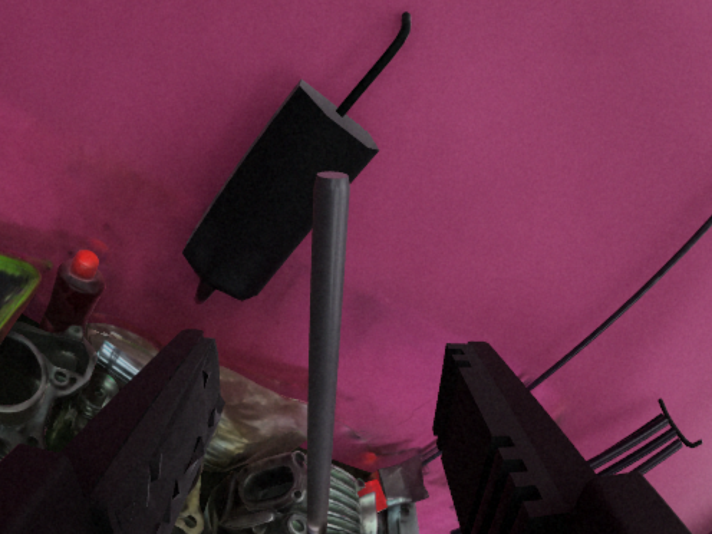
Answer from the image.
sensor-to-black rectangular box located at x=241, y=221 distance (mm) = 247
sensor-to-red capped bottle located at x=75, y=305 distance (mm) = 275
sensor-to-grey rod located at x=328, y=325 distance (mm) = 62
